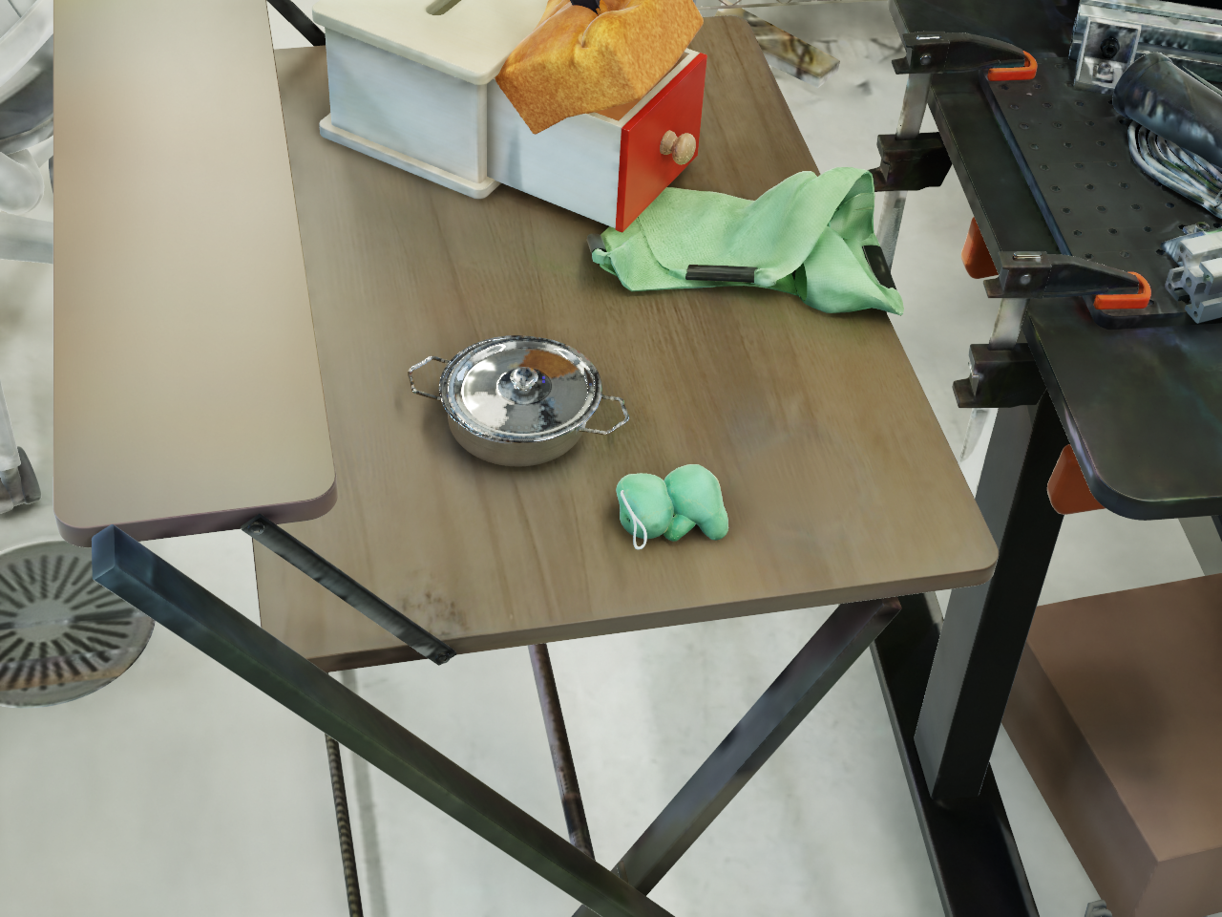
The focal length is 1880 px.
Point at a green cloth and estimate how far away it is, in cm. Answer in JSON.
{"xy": [768, 229], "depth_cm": 131.9}
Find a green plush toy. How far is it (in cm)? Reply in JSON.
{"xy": [651, 506], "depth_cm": 113.1}
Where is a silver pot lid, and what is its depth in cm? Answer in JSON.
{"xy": [555, 387], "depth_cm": 119.3}
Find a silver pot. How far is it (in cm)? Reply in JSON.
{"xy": [471, 440], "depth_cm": 118.0}
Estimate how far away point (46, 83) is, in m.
1.91
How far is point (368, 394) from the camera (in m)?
1.23
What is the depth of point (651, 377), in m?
1.25
